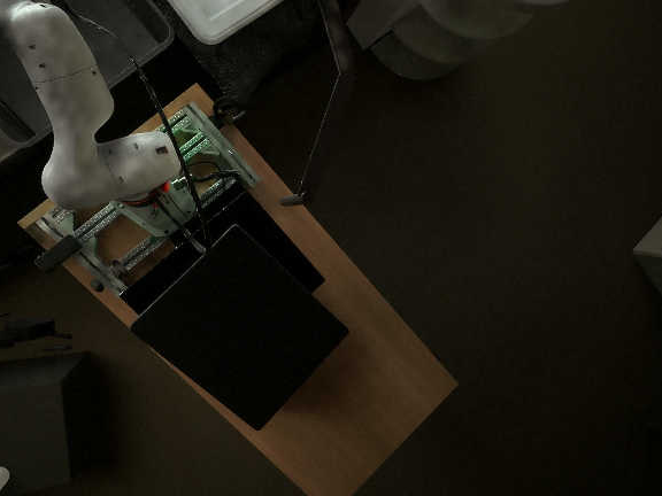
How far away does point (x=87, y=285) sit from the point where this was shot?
about 1.37 meters
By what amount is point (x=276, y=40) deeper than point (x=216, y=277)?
about 0.30 meters
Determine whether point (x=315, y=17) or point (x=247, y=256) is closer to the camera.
point (x=247, y=256)
